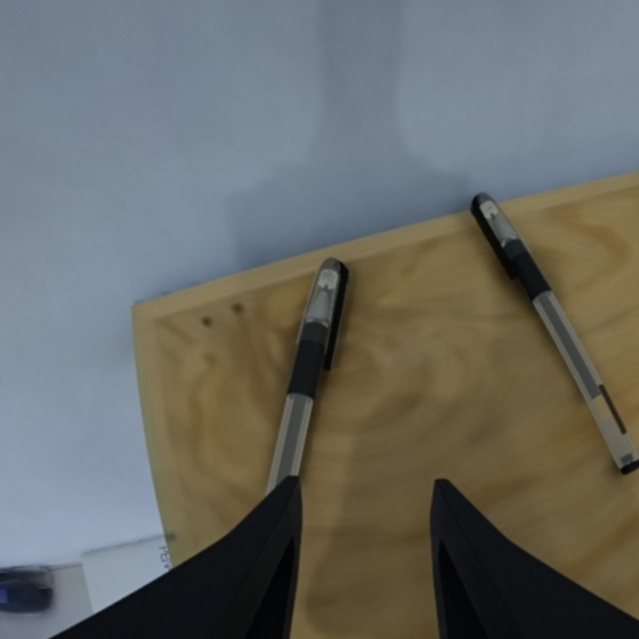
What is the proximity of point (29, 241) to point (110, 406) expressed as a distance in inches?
6.00

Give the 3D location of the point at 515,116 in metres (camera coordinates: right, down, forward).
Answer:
(0.085, -0.089, 0.175)

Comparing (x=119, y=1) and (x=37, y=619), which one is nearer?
(x=119, y=1)

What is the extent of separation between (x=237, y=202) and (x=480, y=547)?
0.150 meters

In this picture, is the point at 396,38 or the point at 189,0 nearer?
the point at 189,0

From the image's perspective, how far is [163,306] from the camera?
20.2cm

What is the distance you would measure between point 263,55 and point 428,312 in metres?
0.121

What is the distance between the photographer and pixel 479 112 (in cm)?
16.9

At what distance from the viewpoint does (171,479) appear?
0.162 meters

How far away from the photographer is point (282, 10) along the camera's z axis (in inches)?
4.51

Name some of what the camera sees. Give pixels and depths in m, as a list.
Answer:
- clear pen (292,427): 0.159 m

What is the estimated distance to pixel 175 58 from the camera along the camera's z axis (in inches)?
4.65

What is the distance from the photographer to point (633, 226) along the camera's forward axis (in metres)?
0.209

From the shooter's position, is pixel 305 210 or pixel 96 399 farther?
pixel 96 399

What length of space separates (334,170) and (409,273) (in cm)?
5.8

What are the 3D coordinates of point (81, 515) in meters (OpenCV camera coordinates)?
(-0.287, 0.232, 0.466)

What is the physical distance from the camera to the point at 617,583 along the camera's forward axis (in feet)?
0.410

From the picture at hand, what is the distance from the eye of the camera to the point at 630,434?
0.154 m
